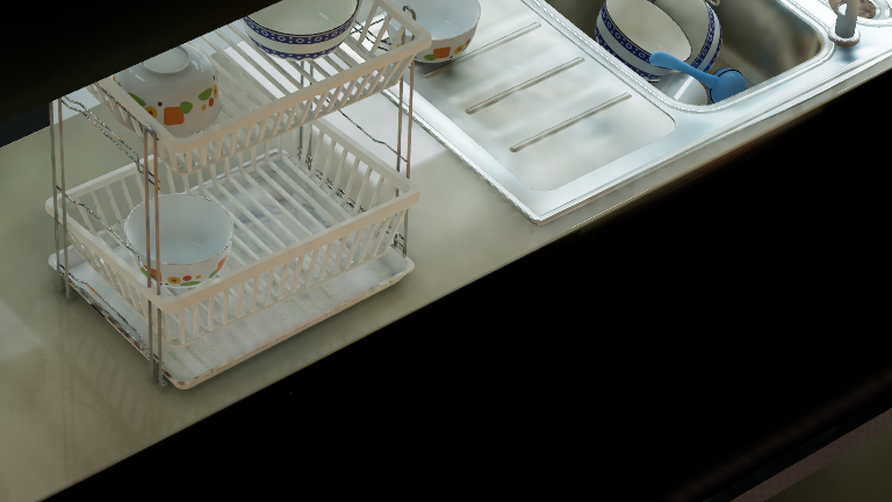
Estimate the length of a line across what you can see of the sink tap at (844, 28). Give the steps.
True size ≈ 6.3 cm
Opposite edges: (844, 4), (844, 47)
Size in the image = 47 - 4 = 43 px
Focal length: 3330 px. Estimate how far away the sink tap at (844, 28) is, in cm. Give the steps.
Distance = focal length * true size / size in the image = 3330 * 6.3 / 43 = 487.9 cm
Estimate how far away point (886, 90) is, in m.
4.937
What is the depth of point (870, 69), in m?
4.858
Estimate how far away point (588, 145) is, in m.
4.701
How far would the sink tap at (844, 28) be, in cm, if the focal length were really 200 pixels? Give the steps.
Distance = focal length * true size / size in the image = 200 * 6.3 / 43 = 29.3 cm
